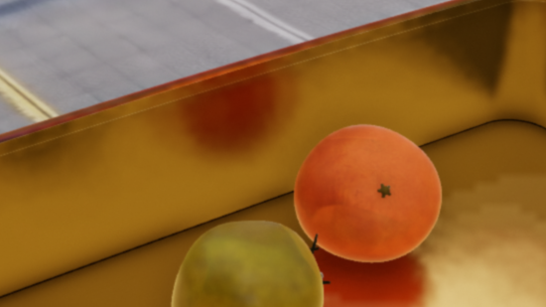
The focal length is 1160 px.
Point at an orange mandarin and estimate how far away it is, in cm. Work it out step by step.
Position in the image: (378, 216)
Edges: (302, 162), (433, 227)
Size in pixels = √((433 − 302)² + (227 − 162)²) = 146 px
Real size ≈ 3.9 cm
Distance = focal length × real size / size in pixels = 1160 × 3.9 / 146 = 31.0 cm
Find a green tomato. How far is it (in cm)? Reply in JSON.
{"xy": [236, 268], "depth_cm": 26.2}
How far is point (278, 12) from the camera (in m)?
0.47
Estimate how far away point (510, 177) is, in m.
0.35
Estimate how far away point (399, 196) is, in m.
0.30
